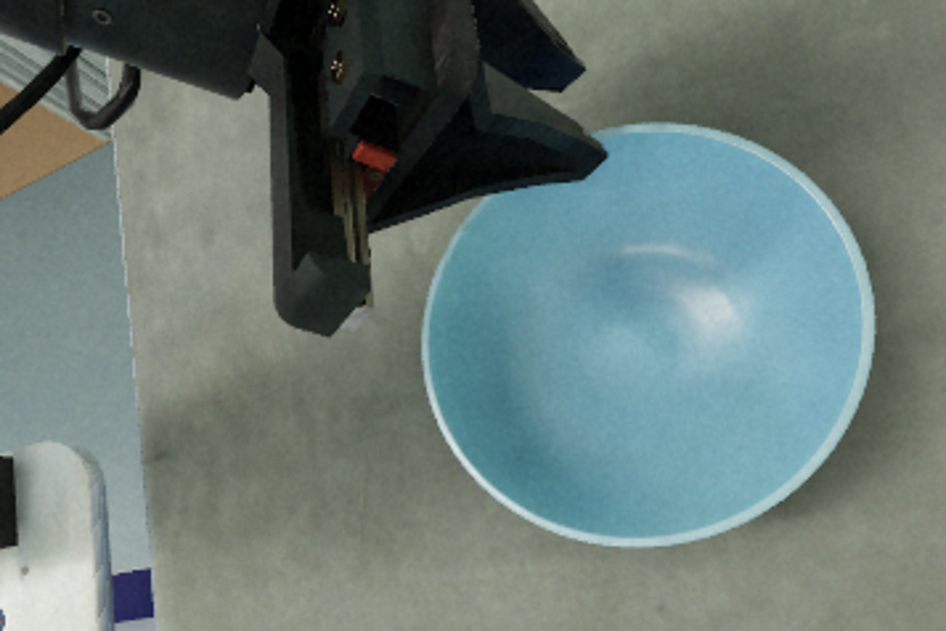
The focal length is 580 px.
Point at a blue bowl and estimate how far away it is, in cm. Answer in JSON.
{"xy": [634, 279], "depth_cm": 23.1}
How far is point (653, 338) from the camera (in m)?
0.228
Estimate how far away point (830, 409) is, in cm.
16.5
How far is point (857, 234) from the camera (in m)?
0.210
